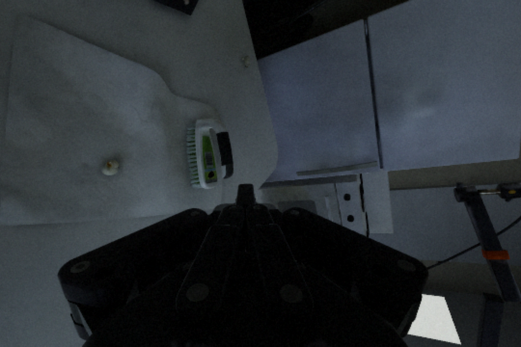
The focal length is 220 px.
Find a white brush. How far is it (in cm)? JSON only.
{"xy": [204, 160], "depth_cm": 33.2}
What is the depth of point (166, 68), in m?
0.326
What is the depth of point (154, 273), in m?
0.098
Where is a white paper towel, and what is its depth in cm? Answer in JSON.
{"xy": [45, 151], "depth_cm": 19.3}
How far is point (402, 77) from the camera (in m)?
0.966
